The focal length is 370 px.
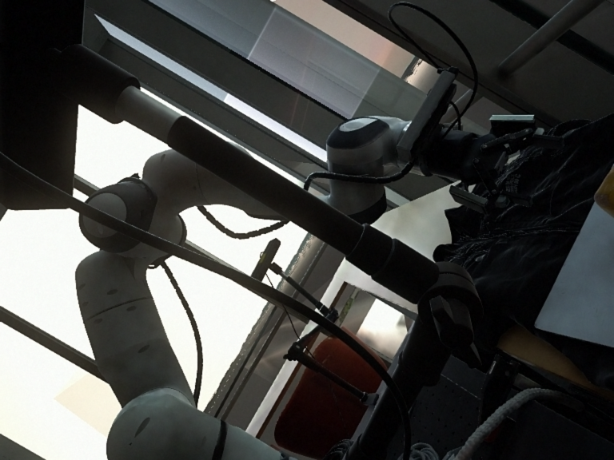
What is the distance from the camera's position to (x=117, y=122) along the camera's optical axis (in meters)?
0.205

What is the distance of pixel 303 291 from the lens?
3.758ft

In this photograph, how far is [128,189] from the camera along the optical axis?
57.0 centimetres

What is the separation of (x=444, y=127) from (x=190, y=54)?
5.174ft

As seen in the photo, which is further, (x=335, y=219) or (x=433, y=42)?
(x=433, y=42)

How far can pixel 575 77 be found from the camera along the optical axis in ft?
2.688

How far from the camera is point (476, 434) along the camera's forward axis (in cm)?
46.1

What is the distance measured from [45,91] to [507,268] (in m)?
0.669

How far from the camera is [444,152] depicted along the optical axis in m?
0.566

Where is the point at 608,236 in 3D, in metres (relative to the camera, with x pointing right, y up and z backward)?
(0.388, -0.009, -0.482)

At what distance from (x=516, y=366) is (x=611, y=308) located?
0.139m

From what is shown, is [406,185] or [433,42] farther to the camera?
[406,185]

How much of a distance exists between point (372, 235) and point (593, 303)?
1.312 ft

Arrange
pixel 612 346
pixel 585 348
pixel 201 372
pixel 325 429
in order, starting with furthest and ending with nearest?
pixel 325 429, pixel 201 372, pixel 585 348, pixel 612 346

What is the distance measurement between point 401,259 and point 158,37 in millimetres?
2004

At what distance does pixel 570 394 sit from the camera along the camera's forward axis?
1.635 ft

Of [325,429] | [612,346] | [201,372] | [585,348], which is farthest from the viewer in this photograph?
[325,429]

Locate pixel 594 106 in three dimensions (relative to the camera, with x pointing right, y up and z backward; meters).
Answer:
(0.628, 0.270, -0.817)

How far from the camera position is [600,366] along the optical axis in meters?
0.408

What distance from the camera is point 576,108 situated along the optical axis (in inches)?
32.07

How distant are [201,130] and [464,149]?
47.3 cm

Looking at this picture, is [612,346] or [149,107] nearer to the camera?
[149,107]

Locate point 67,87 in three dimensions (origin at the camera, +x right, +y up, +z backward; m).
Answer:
(-0.122, 0.072, -0.190)
